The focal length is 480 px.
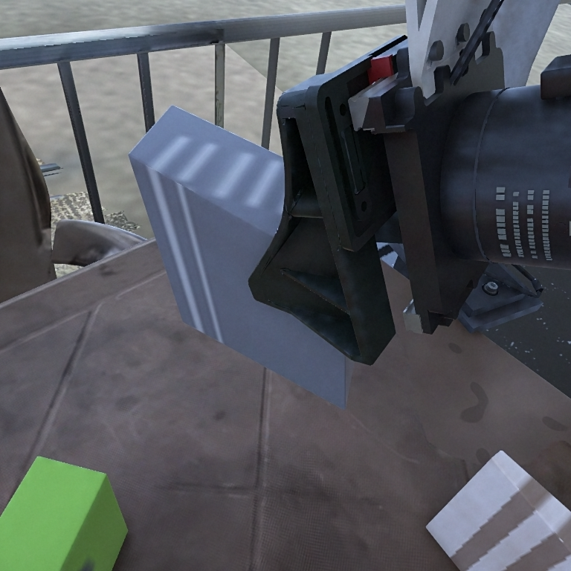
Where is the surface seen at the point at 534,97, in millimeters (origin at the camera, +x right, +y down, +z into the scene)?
(71, -54, 138)

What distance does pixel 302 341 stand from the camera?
24.0 centimetres

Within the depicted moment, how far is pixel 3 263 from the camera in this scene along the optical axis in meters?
0.69

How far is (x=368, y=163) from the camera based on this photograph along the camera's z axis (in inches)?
5.97

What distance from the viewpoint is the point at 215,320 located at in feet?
0.94

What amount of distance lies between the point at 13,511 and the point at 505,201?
0.25 meters

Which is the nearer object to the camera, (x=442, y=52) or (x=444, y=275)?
(x=442, y=52)

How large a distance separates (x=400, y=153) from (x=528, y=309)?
1.354 feet

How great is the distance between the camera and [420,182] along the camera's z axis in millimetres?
140

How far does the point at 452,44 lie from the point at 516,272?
155.9 cm

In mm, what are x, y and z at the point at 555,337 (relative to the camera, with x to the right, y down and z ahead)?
(770, 147, 1369)

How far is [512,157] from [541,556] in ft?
0.73

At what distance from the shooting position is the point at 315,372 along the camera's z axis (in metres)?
0.25

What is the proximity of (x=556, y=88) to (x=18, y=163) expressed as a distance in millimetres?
637

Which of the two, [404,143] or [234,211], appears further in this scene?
[234,211]

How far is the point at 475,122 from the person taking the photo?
0.471ft

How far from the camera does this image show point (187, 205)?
230 millimetres

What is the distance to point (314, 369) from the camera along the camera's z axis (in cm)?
24.9

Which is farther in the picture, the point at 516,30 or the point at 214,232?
the point at 516,30

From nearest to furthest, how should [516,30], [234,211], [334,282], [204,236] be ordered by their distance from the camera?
[334,282] → [234,211] → [204,236] → [516,30]

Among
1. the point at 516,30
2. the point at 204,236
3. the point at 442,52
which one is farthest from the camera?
the point at 516,30

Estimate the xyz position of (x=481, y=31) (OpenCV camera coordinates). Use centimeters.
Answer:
(5.4, -7.0, 13.3)

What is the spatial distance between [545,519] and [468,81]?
8.40 inches
